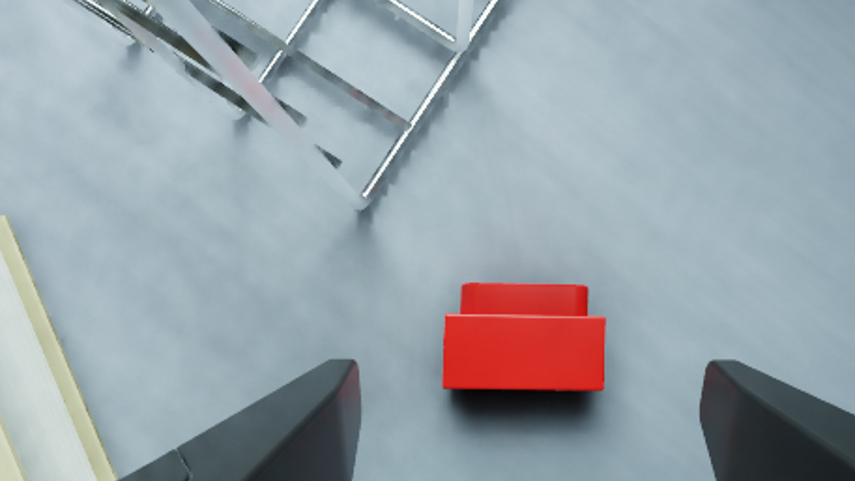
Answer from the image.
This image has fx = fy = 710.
Query: Along the approach axis only, how far from the fingertips to pixel (103, 75)?
Result: Roughly 3 inches.
Query: Tell me if pixel (103, 75) is further right than the fingers.
Result: No.
